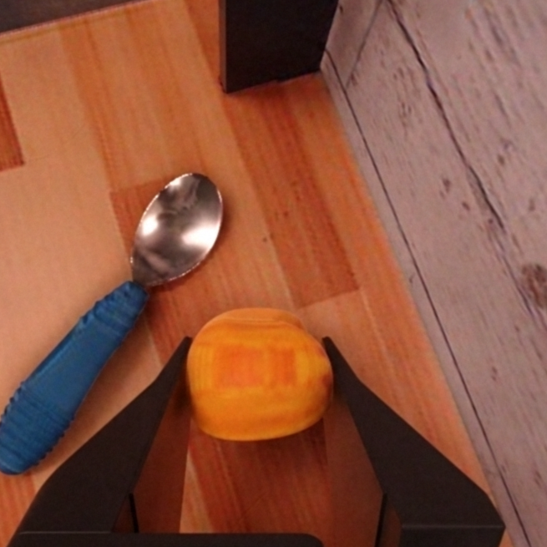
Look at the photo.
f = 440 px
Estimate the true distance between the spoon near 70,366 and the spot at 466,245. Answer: 14.3 centimetres
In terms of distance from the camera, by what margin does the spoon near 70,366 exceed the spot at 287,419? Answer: The spoon near 70,366 sits 3.9 centimetres further back.
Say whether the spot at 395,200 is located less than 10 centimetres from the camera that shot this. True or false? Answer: false
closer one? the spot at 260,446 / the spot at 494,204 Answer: Should be the spot at 494,204.
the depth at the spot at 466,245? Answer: Its depth is about 14.8 centimetres.
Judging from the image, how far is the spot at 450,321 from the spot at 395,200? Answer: Estimated: 5.4 centimetres.
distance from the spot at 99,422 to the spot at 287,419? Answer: Close to 9.3 centimetres.
